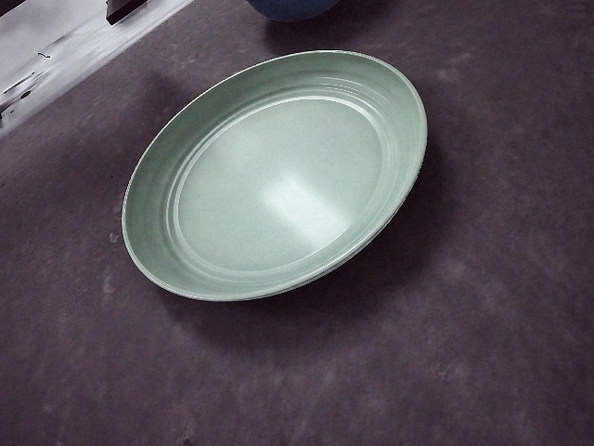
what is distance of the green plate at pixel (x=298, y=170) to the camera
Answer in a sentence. The range from the camera to the green plate at pixel (x=298, y=170) is 21.4 cm.
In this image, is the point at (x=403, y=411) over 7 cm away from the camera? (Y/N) Y
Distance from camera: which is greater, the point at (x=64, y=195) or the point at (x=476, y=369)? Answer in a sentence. Measured from the camera, the farther of the point at (x=64, y=195) and the point at (x=476, y=369) is the point at (x=64, y=195).
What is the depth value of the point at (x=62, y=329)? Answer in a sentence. From where the picture was taken, the point at (x=62, y=329) is about 21.4 cm away.
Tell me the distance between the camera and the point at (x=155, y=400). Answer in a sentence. Seen from the camera, the point at (x=155, y=400) lies at a depth of 16.6 cm.
